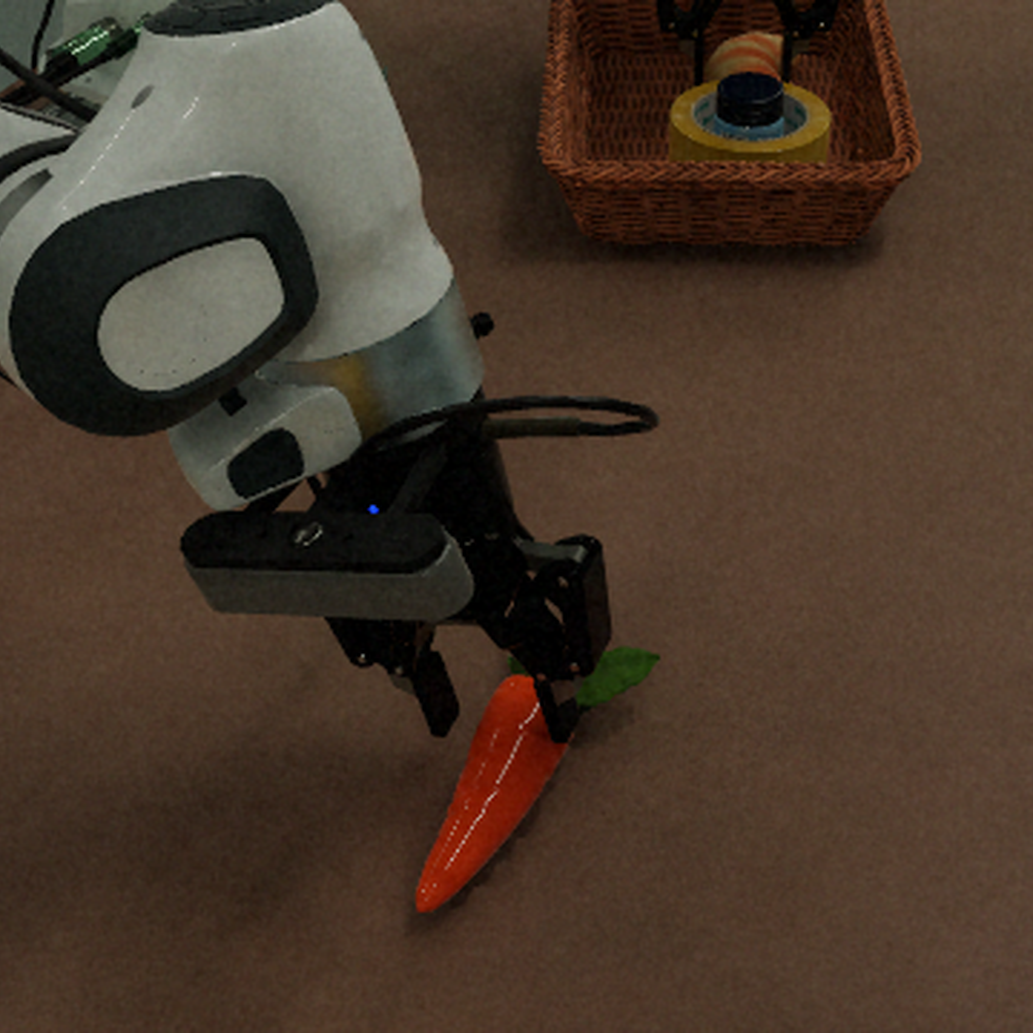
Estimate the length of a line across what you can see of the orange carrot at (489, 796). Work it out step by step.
Physical span: about 3.3 cm
Edges: (459, 782), (524, 813)
Span in pixels = sqrt((524 - 459)^2 + (813 - 782)^2) = 72 px
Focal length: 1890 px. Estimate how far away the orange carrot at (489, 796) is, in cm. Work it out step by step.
Depth = focal length * physical span / span in pixels = 1890 * 3.3 / 72 = 86.6 cm
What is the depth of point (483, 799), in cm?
84.6
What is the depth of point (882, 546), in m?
1.025
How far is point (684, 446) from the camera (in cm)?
109.9
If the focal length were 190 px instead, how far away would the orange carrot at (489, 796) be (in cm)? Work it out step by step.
Depth = focal length * physical span / span in pixels = 190 * 3.3 / 72 = 8.7 cm
